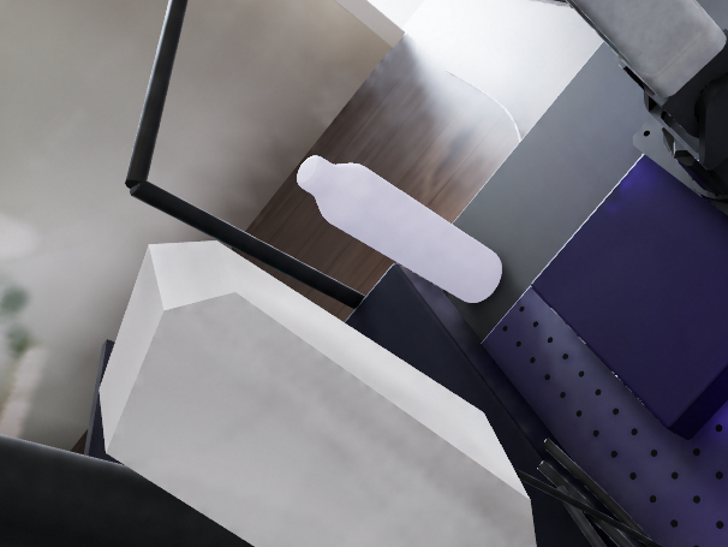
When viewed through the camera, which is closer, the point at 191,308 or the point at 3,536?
the point at 191,308

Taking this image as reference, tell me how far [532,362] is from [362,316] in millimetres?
187

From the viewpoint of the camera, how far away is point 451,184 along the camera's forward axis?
213.0cm

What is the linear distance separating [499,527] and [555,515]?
1.730 feet

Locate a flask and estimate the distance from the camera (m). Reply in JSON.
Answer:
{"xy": [403, 227], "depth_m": 0.805}

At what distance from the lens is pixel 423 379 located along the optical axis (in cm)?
18.7

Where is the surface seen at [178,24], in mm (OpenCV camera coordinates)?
(-177, -237, 838)

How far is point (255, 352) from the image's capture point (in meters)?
0.16

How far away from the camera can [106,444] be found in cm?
16.5

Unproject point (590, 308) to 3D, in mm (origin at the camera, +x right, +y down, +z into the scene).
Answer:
(193, 29, 746)

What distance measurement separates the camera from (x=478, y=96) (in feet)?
7.16

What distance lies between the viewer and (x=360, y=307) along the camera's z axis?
36.07 inches

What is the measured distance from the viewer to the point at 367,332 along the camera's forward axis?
89.5 centimetres

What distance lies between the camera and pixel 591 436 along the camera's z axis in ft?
2.44

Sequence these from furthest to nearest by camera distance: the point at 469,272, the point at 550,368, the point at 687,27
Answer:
the point at 469,272
the point at 550,368
the point at 687,27

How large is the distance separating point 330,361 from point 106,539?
0.08 m

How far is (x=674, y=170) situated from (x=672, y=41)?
0.19 metres

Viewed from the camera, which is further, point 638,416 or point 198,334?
point 638,416
